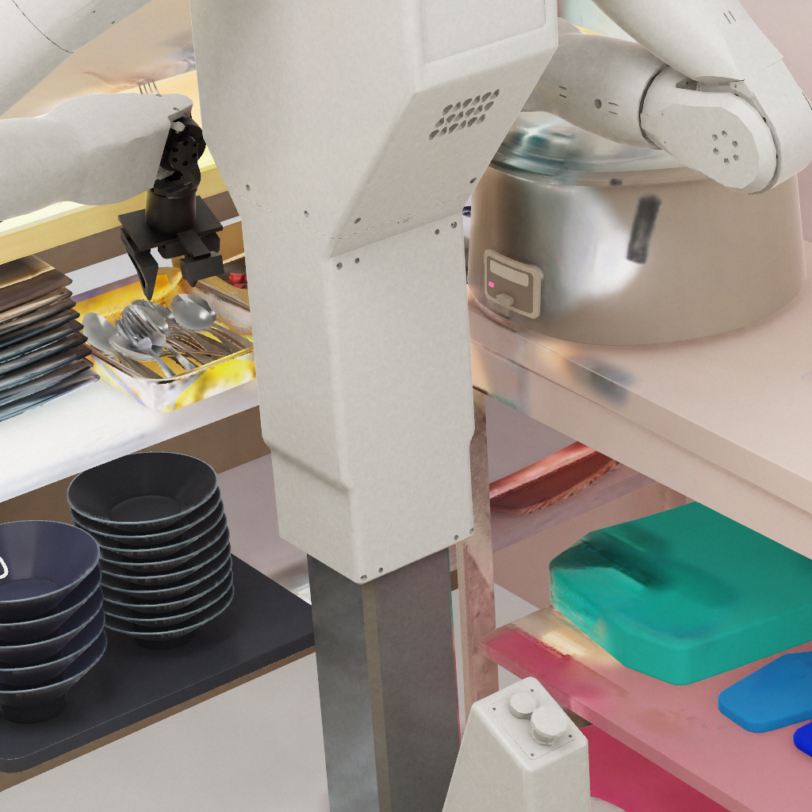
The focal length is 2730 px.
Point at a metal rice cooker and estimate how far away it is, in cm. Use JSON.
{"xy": [607, 239], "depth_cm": 308.9}
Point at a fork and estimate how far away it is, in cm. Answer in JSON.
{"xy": [158, 335], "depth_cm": 330.9}
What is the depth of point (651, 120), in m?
2.79
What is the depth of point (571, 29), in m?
2.93
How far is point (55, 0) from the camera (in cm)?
257.8
